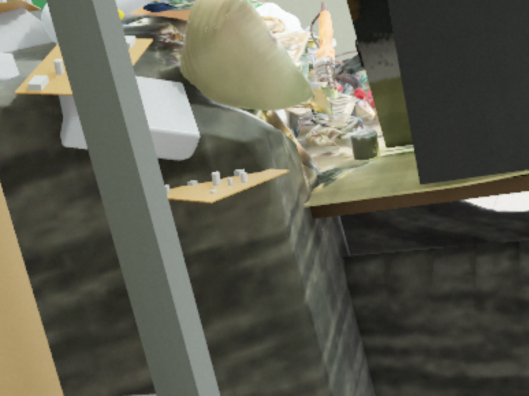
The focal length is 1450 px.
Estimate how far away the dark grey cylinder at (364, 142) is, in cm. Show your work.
Actual span ≈ 4.9 cm
Edges: (362, 130), (367, 159)
Span in the image = sqrt((367 - 362)^2 + (159 - 130)^2) = 29 px
Depth = focal length * actual span / span in the image = 1450 * 4.9 / 29 = 245.0 cm
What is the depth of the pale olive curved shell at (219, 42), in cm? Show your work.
Actual span ≈ 19.4 cm
Edges: (192, 5), (269, 110)
Span in the image = sqrt((269 - 192)^2 + (110 - 5)^2) = 130 px
Depth = focal length * actual span / span in the image = 1450 * 19.4 / 130 = 216.4 cm
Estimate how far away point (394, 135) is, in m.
2.304
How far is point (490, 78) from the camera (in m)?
2.057
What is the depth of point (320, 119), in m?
2.261
